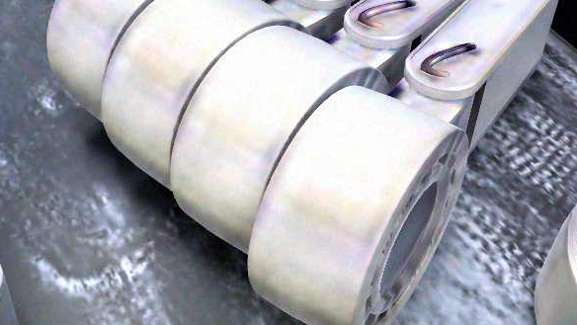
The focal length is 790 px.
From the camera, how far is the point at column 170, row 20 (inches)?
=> 9.1 in
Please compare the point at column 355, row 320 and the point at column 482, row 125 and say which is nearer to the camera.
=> The point at column 355, row 320
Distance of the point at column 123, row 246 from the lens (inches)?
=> 10.1 in
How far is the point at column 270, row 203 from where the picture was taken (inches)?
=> 7.7 in
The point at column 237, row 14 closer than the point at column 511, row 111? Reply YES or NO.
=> YES
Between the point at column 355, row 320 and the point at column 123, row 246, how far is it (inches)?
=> 3.7 in
